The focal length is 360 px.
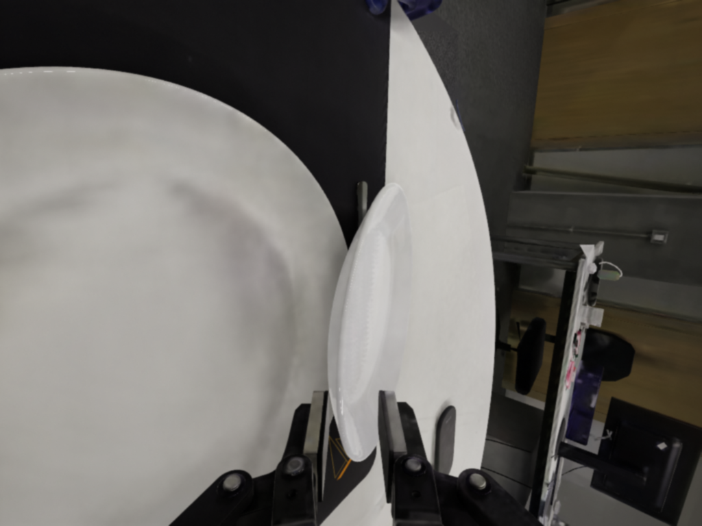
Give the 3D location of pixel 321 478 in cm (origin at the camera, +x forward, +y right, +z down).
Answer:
(12.3, -1.0, 7.4)

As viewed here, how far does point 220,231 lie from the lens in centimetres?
17.4

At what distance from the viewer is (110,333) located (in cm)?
14.3

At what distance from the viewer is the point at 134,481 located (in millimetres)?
159

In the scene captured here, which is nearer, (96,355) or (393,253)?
(96,355)

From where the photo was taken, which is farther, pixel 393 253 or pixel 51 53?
pixel 393 253

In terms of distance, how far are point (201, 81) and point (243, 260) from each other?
86mm

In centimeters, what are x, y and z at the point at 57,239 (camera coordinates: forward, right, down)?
(12.6, -10.3, -0.8)

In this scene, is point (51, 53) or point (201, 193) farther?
point (201, 193)

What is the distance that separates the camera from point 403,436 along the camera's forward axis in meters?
0.127

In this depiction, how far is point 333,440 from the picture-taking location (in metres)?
0.298

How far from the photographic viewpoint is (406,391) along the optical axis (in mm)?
397

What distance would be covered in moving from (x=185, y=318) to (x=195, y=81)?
10.9 centimetres

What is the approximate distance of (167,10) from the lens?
0.498 feet

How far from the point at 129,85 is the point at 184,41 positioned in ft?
0.165

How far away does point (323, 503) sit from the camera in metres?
0.300

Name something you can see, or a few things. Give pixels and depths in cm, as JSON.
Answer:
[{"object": "black flat case", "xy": [444, 465], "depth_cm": 50.7}, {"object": "small white plate", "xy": [377, 240], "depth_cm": 26.6}]

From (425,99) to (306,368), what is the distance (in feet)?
0.846
